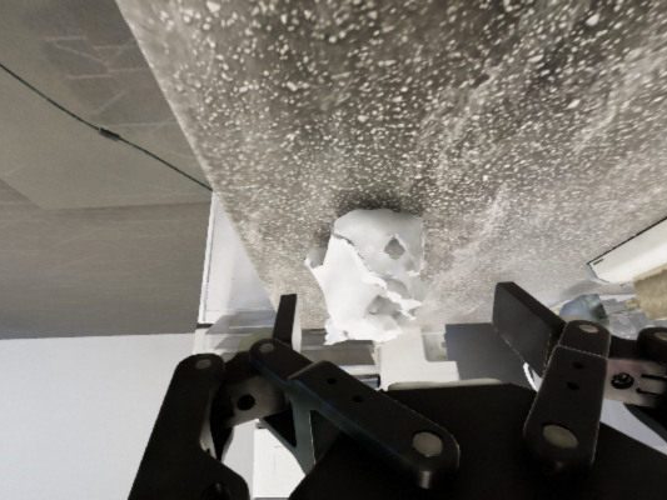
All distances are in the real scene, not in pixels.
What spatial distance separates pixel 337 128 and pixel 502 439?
0.155m

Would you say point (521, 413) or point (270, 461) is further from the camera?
point (270, 461)

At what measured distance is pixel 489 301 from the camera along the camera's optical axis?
525 mm

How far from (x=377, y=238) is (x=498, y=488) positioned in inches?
6.93

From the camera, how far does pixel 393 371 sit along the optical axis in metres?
0.932

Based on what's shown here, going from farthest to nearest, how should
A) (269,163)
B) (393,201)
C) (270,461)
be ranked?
(270,461) > (393,201) > (269,163)

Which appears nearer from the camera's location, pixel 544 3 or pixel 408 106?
pixel 544 3

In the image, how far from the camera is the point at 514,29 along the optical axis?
0.146 metres

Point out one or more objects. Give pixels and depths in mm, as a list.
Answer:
- white paper trash [348,286]: 259 mm

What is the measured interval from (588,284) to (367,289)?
356 millimetres

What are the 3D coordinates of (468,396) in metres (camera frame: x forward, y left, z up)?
(0.093, -0.034, -0.037)

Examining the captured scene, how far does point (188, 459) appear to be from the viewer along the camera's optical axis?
7.5 centimetres

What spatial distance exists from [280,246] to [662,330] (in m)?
0.255

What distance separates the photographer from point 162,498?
0.220ft

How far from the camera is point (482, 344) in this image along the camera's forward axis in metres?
1.319

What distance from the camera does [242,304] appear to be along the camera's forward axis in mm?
993

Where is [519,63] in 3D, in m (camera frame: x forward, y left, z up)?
(0.160, -0.080, 0.080)

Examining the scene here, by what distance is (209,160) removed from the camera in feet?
0.683
